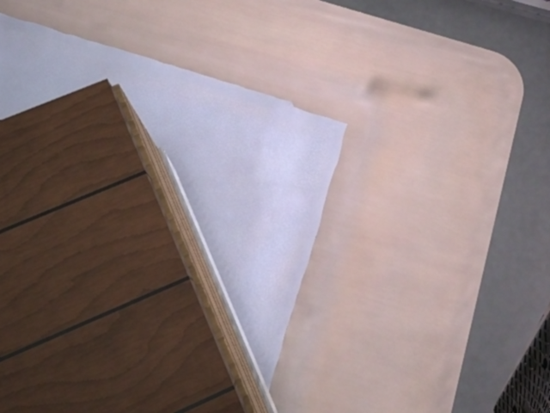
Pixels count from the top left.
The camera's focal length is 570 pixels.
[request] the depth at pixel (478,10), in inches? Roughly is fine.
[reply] Pixel (478,10) sits about 41 in away.
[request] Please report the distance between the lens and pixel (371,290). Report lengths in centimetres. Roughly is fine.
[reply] Around 33 cm.
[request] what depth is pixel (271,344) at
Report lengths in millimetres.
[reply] Roughly 304 mm from the viewpoint.
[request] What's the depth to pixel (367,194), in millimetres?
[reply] Roughly 337 mm from the viewpoint.
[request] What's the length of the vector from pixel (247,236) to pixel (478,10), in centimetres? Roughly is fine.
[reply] They're about 92 cm apart.
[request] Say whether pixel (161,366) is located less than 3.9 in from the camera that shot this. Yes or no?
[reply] no
